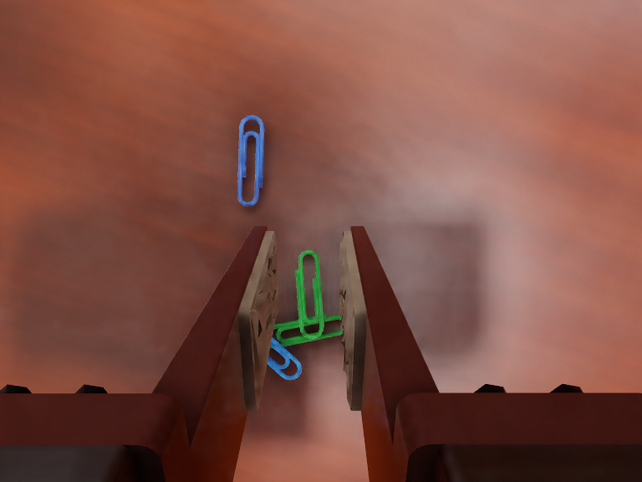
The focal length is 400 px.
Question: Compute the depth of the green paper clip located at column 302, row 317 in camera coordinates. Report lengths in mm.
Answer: 128 mm

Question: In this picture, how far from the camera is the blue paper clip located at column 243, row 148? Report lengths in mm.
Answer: 125 mm

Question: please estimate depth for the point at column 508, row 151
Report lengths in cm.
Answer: 12.8 cm

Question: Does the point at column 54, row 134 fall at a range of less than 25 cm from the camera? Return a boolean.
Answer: true

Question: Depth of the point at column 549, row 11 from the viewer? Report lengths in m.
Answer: 0.124 m

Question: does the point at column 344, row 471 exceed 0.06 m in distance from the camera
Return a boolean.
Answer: true

